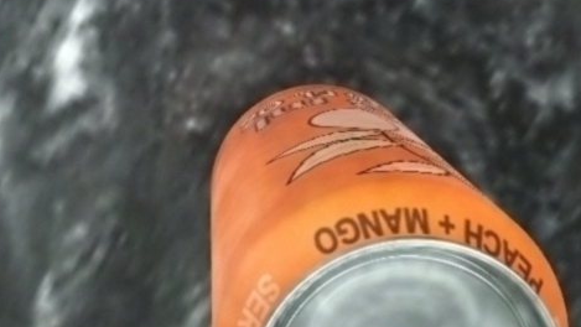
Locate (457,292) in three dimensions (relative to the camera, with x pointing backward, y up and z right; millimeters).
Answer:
(-167, -22, 28)

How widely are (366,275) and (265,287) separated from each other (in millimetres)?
17

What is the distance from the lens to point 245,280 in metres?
0.17

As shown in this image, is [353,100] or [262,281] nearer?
[262,281]

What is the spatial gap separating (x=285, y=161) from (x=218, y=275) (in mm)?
32

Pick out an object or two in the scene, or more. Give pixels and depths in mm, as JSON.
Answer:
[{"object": "orange can", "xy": [322, 252], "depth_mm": 165}]

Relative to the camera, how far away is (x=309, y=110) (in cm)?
25.7

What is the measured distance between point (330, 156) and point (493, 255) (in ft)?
0.15

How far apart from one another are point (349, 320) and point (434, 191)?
0.089 feet

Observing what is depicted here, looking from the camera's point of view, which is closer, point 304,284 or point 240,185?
point 304,284

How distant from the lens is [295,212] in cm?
17.4

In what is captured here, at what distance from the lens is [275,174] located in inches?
8.15

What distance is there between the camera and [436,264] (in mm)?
165

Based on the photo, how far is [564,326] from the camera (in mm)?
178

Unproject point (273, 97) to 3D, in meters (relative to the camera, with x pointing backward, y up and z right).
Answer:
(-0.297, 0.020, -0.005)

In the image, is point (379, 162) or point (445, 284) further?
point (379, 162)

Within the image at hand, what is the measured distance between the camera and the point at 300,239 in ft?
0.55

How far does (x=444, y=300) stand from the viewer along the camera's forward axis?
0.548 feet
